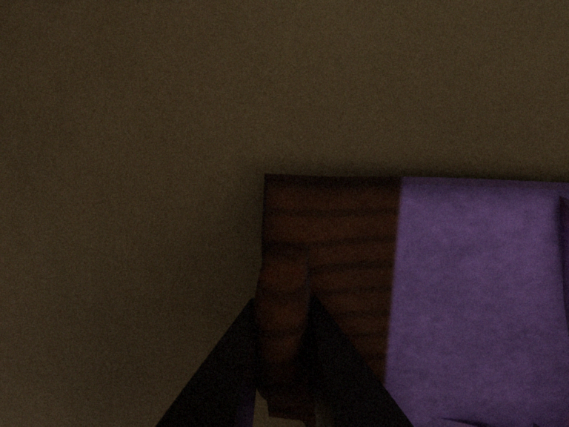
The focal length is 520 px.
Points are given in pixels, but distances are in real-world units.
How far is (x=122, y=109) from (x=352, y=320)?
0.365 ft

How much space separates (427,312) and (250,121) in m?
0.076

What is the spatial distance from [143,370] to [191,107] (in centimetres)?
17.7

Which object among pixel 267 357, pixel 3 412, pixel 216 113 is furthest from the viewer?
pixel 3 412

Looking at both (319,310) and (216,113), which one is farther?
(216,113)

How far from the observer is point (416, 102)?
0.431 ft

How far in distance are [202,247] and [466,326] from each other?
0.107 metres

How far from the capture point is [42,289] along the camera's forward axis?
297 millimetres

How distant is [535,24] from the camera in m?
0.110

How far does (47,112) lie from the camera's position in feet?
0.682

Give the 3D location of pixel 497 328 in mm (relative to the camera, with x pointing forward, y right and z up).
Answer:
(134, 55, -29)

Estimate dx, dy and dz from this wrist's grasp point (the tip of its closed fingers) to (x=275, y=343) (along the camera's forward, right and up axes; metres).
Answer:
(-0.018, -0.002, -0.004)

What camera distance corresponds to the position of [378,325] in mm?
137

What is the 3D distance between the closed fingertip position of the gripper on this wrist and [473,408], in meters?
0.061

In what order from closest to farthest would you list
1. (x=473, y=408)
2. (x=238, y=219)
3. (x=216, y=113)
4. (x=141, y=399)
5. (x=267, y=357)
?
1. (x=267, y=357)
2. (x=473, y=408)
3. (x=216, y=113)
4. (x=238, y=219)
5. (x=141, y=399)

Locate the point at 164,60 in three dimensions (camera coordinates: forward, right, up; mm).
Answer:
(164, -38, 48)

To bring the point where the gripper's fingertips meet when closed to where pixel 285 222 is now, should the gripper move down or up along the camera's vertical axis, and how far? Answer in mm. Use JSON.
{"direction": "up", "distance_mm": 22}

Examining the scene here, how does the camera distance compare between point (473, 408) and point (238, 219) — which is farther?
point (238, 219)

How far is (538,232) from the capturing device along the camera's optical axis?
0.403 feet

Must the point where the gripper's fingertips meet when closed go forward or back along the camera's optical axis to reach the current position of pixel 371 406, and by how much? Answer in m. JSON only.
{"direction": "back", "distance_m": 0.041}

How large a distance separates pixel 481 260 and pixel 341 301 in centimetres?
3.6

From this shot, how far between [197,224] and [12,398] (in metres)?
0.347

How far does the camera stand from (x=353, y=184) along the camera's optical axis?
0.124 m

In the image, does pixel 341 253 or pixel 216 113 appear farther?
pixel 216 113

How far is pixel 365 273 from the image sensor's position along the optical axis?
13.1 cm

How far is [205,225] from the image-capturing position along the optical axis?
0.197 m

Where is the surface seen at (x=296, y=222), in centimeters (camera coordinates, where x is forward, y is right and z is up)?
(12.6, 0.3, -0.2)
